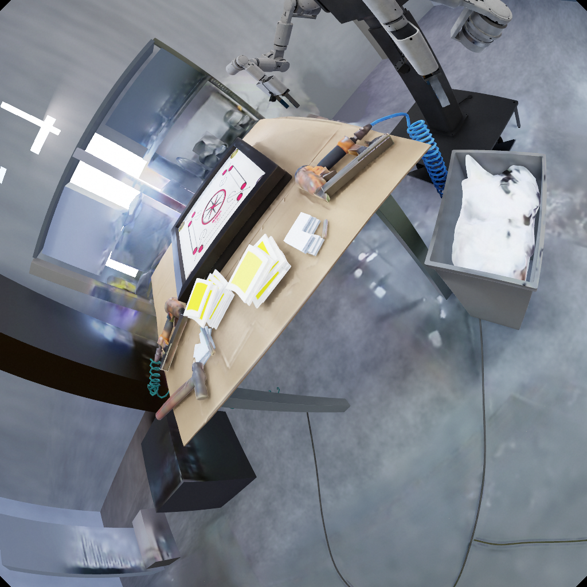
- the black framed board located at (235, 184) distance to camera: 852 mm
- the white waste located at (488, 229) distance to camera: 549 mm
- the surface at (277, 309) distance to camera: 591 mm
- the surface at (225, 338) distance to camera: 679 mm
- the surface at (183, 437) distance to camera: 674 mm
